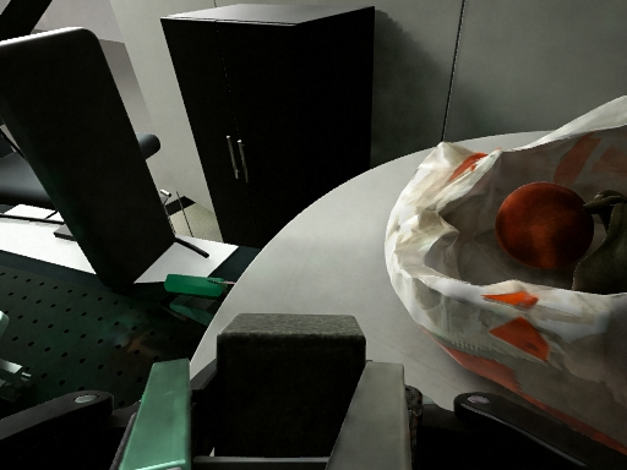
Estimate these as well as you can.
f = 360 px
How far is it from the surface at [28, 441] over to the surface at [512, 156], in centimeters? around 39.9 centimetres
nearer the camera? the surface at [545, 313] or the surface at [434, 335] the surface at [545, 313]
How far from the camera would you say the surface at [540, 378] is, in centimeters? around 21.2 centimetres
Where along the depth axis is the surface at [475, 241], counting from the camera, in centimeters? around 36.5 centimetres
